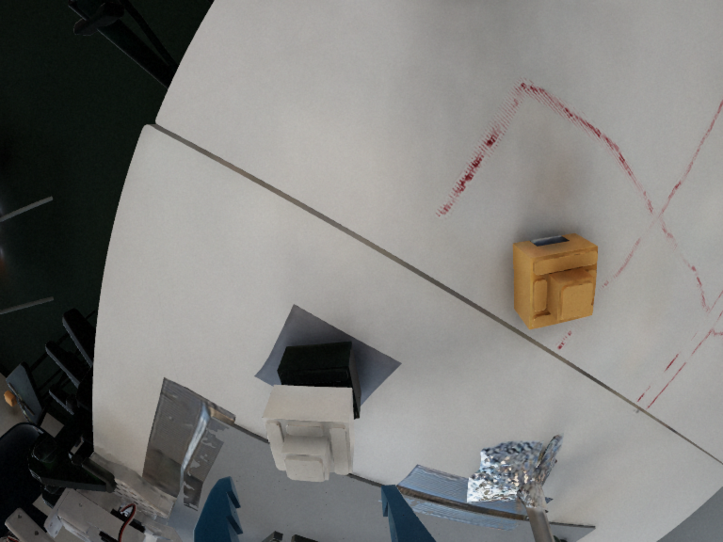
depth of the white block near <306, 454> = 11.0 centimetres.
the yellow-orange block near <566, 295> vs the spot at <95, 278> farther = The spot at <95, 278>.
direct distance the spot at <668, 453>–the yellow-orange block near <566, 295> = 27.7 centimetres.
Euclidean the white block near <306, 454>–the spot at <265, 504> = 16.5 centimetres.
distance between the spot at <95, 278> and the spot at <264, 93> = 127.7 centimetres.
the spot at <70, 447> depth (from camera) = 20.6 centimetres.
camera range to the spot at <451, 501> = 21.0 centimetres.
